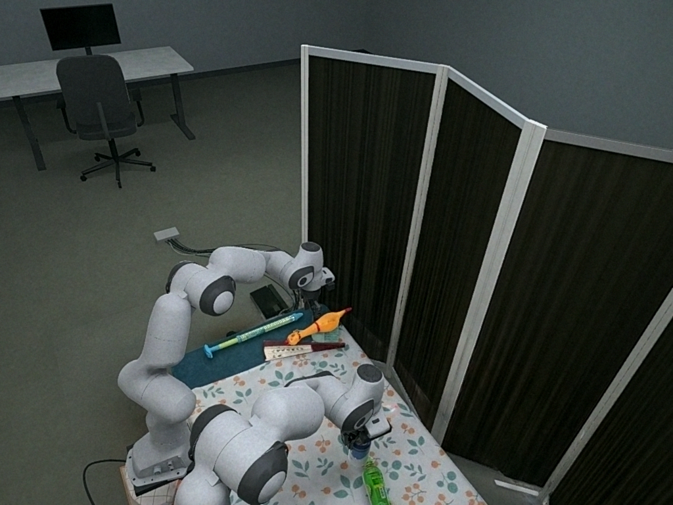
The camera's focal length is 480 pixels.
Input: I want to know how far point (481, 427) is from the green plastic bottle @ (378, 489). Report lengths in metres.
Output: 0.83 m.
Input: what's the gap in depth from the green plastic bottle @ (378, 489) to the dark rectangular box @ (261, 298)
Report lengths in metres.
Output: 1.69 m.
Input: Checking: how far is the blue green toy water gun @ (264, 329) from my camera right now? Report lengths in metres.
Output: 2.03 m.
